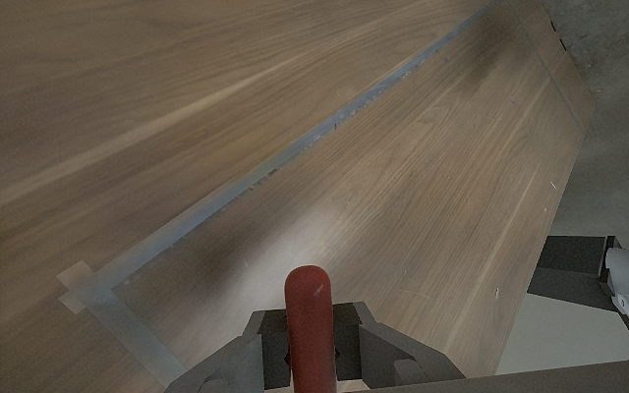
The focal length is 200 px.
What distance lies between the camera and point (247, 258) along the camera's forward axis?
0.683 ft

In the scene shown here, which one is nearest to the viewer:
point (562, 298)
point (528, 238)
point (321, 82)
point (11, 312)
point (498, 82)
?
point (11, 312)

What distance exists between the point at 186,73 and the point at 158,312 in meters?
0.238

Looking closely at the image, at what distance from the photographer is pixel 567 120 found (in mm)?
583

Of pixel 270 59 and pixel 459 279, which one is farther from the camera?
pixel 459 279

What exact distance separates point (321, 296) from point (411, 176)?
11.73 inches

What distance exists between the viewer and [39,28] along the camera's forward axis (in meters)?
0.175

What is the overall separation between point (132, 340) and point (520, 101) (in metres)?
0.816

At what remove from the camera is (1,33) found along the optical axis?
165 mm

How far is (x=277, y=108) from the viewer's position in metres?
0.247

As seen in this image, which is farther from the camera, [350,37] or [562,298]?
[562,298]

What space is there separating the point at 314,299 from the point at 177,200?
18.7 centimetres

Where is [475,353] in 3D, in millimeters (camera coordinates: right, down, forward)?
(247, 241, 306)

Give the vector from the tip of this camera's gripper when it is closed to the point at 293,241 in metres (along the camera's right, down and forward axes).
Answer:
(-0.023, -0.001, 0.146)

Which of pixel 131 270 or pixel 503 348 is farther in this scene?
pixel 503 348

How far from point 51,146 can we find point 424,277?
43.1 centimetres

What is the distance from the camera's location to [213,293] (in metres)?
0.192

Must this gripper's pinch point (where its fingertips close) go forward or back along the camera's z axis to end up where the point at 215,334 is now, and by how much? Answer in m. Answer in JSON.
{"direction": "forward", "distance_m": 0.105}

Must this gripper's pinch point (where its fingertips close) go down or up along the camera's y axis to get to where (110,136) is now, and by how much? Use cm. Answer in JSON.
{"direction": "up", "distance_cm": 10.8}

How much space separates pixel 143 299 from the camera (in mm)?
173

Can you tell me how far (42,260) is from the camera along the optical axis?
15.4 centimetres

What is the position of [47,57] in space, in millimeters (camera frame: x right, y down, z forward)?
(-233, -121, 174)

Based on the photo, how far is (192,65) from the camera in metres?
0.218

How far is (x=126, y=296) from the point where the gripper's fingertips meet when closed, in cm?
18.2

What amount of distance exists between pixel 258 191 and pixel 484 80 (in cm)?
55.2

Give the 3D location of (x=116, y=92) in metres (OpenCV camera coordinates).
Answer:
(-0.187, -0.098, 0.188)

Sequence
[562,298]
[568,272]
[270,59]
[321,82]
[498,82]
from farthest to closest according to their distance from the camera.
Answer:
[562,298] → [568,272] → [498,82] → [321,82] → [270,59]
